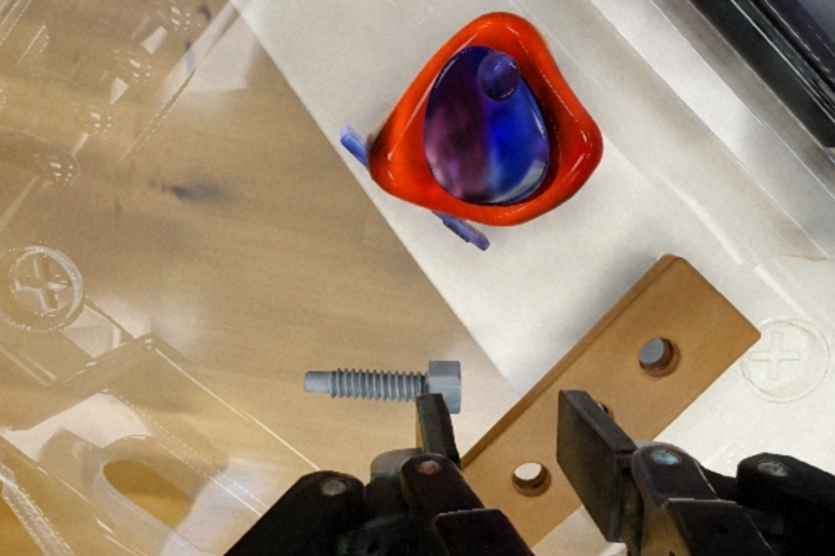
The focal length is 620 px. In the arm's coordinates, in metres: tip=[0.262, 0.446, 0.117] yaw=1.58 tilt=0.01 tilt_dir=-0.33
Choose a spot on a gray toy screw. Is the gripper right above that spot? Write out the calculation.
Gray toy screw: at (350, 382)
Going straight down, the gripper lands at: (470, 361)
Gap right in the picture ≈ -0.041 m
Gap up in the picture ≈ -0.003 m
Picture right, in the arm's axes = (cos(yaw), sin(yaw)) = (cos(1.58), sin(1.58)) = (-0.009, 1.000)
Picture up, in the arm's axes = (-sin(yaw), cos(yaw)) = (-1.000, -0.009)
Move = gap right × picture right + gap up × picture up = -0.041 × (-0.009, 1.000) + (-0.003) × (-1.000, -0.009) = (0.003, -0.041) m
Target = tip + move = (0.262, 0.446) + (0.003, -0.041) = (0.265, 0.405) m
Length of the move = √(0.003² + (-0.041)²) = 0.041 m
Lined up (within 0.02 m)? 0.041 ≥ 0.02, so no
